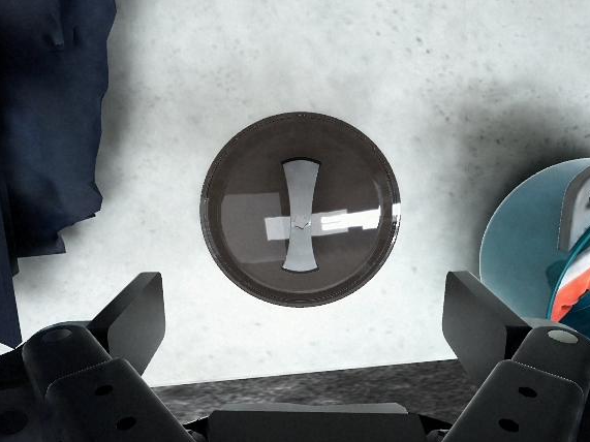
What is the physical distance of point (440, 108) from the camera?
0.228 metres

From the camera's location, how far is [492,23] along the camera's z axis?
0.713 ft

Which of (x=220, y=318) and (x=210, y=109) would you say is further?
(x=220, y=318)

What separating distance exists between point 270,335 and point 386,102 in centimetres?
15.3

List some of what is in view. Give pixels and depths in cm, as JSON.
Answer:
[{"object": "dark blue cloth", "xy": [25, 23], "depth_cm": 17.1}]

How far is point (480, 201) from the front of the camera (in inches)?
9.48

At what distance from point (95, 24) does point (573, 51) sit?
0.238m

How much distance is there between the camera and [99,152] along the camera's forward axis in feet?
0.767

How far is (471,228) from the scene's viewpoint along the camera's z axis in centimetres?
24.5

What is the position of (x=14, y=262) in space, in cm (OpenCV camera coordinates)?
(-14.9, 2.2, 22.5)

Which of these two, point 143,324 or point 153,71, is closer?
point 143,324

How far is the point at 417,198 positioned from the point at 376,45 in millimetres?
86

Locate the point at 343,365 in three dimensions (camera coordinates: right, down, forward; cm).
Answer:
(3.0, 9.0, 26.7)

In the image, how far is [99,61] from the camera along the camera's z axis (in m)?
0.195

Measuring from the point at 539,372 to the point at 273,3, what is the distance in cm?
20.7

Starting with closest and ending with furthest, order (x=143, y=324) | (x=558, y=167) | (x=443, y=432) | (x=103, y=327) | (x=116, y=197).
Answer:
(x=443, y=432), (x=103, y=327), (x=143, y=324), (x=558, y=167), (x=116, y=197)

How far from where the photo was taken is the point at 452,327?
124 mm

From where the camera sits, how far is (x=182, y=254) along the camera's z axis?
9.79 inches
